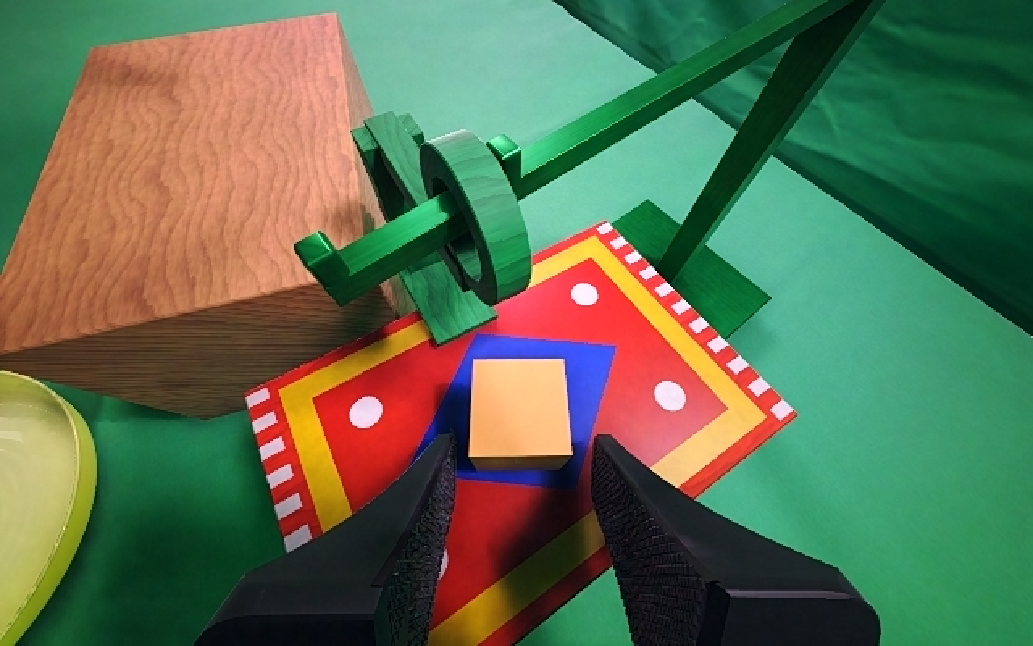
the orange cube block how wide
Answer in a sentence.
The breadth of the orange cube block is about 2.9 centimeters.
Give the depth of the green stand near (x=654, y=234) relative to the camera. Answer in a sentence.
The range from the camera to the green stand near (x=654, y=234) is 25.9 centimeters.
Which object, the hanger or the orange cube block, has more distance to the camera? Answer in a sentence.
When the hanger and the orange cube block are compared by camera distance, the farther is the orange cube block.
